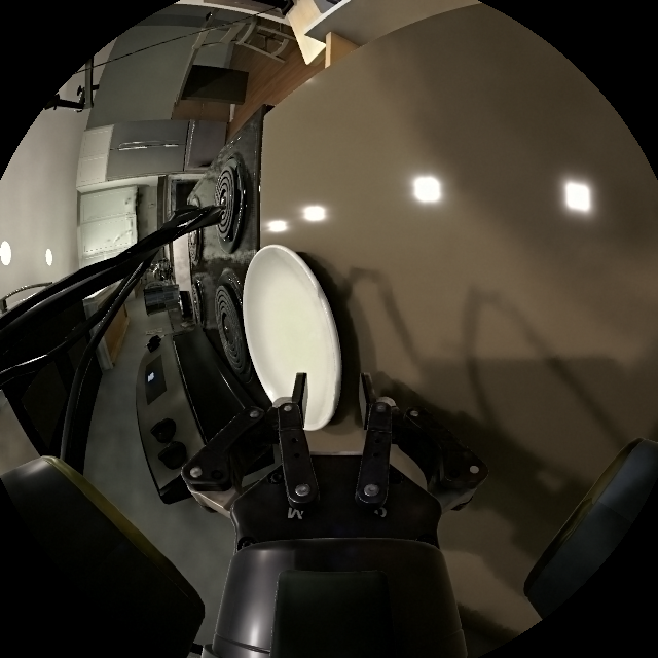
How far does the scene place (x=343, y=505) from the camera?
3.06 inches

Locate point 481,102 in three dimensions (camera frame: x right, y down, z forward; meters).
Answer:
(0.084, -0.125, 0.077)

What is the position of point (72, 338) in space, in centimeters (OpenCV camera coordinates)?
(-11.0, 0.4, 6.6)

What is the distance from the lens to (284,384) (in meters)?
0.309

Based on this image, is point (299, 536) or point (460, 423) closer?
point (299, 536)

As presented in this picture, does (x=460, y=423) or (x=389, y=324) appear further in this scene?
(x=389, y=324)

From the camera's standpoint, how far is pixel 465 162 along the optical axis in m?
0.101

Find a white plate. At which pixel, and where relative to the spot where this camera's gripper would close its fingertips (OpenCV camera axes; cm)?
(296, 309), offset (-3.7, -5.9, 8.1)

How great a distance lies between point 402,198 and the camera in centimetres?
14.0

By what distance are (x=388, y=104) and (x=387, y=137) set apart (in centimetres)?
2.9

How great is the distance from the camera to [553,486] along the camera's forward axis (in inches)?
3.33

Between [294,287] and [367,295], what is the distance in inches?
3.63

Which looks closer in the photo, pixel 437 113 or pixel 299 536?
pixel 299 536

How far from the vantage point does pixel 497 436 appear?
0.119m

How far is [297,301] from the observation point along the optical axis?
25.3 centimetres

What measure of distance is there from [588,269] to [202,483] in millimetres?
195

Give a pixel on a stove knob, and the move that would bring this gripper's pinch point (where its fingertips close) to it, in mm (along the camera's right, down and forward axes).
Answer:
[172, 451], offset (-287, 183, 171)

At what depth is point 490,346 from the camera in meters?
0.117

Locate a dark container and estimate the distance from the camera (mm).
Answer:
[153,297], 1334 mm

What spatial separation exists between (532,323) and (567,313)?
20 millimetres
